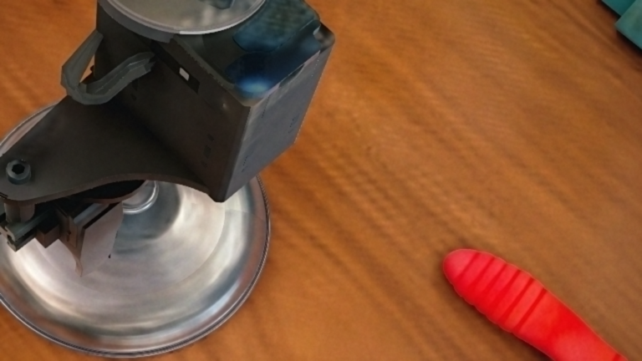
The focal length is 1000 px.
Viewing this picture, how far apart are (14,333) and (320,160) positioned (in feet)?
0.39

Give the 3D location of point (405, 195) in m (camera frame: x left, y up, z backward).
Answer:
(-0.030, -0.005, -0.354)

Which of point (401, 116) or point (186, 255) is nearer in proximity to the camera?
point (186, 255)

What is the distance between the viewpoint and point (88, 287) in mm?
300

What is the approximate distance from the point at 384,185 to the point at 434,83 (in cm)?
5.1

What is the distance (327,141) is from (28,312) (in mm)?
119

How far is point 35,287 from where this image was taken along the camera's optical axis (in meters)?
0.30

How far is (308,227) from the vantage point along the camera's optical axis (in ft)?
1.11

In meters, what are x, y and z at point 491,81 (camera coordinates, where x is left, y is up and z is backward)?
(-0.066, 0.038, -0.386)

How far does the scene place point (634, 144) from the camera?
38.9cm

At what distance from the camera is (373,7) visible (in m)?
0.39

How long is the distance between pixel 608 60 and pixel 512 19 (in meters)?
0.04

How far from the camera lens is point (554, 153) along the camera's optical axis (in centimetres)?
37.8

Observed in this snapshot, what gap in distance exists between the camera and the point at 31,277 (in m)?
0.30

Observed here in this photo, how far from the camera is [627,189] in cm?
37.8

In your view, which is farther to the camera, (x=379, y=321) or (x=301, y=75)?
(x=379, y=321)

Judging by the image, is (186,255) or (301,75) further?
(186,255)
